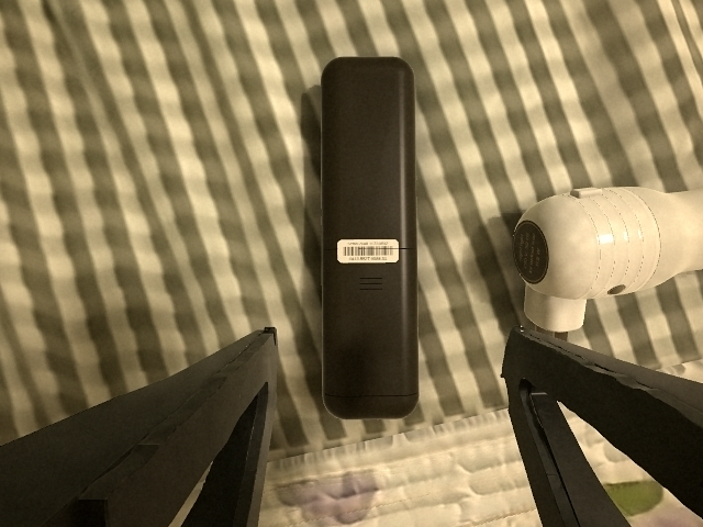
Seen from the wrist camera, the white handheld appliance seen at 562,267 is offset from the fingertips by 3 inches right.
Seen from the wrist camera, the point at 229,293 is offset from the fingertips by 3 inches left.
Seen from the wrist camera, the point at 637,267 is offset from the fingertips by 4 inches right.
To grasp the point at 288,459, the jaws have to slide left.
